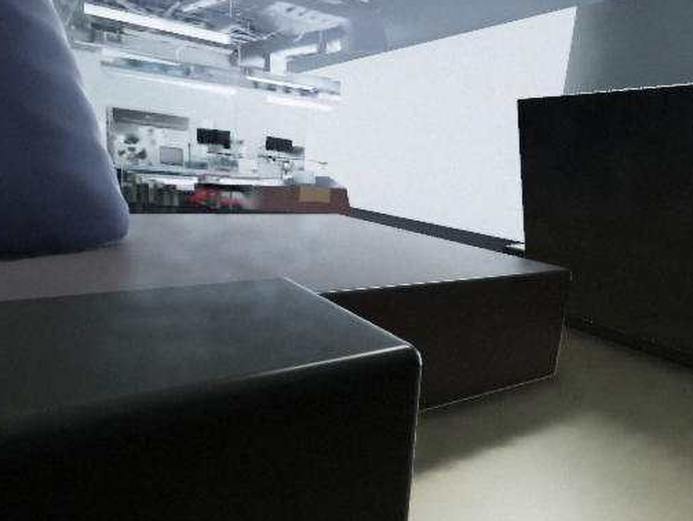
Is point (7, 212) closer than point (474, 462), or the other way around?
point (474, 462)

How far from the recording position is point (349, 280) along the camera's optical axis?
11.90 inches

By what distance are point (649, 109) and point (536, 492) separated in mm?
307

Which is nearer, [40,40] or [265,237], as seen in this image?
[40,40]

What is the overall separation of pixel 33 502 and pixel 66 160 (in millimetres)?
272

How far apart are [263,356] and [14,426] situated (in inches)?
2.40

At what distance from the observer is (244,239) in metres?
0.430

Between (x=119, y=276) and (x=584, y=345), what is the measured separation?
16.21 inches

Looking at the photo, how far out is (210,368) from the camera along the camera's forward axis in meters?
0.136

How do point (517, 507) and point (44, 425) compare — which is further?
point (517, 507)

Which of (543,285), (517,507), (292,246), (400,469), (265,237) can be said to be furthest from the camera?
(265,237)

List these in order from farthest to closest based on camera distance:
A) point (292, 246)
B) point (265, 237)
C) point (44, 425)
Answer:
point (265, 237)
point (292, 246)
point (44, 425)

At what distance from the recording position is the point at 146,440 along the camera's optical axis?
117 millimetres

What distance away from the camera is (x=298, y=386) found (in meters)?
0.136

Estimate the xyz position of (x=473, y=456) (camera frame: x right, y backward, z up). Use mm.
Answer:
(73, -284, -114)

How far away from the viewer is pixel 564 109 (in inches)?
17.87

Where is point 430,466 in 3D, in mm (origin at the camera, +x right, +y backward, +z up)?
(47, -274, -115)

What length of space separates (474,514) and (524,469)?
5.4 centimetres

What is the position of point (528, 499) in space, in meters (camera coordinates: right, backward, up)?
(0.093, -0.248, -0.122)

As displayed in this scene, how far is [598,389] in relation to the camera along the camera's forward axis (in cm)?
38.0

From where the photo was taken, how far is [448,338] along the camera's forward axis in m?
0.326

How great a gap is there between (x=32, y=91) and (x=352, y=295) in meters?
0.226

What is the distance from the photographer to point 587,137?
0.442m
